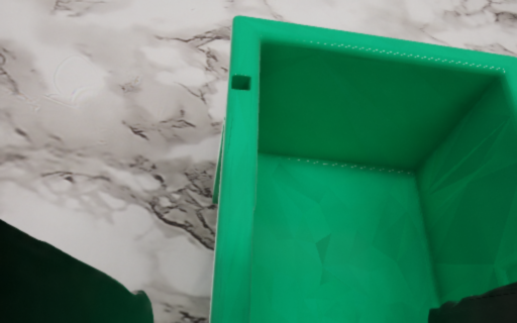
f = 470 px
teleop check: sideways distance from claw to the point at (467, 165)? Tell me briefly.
8 centimeters to the right or so.
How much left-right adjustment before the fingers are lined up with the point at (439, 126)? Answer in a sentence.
My estimate is 8 centimeters to the right.
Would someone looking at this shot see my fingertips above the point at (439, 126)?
No.
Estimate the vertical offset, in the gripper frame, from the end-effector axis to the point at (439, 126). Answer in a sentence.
It's 1 centimeter down.
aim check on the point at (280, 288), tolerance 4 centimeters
No
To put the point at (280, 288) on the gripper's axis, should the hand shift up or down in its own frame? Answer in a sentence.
Shift down.
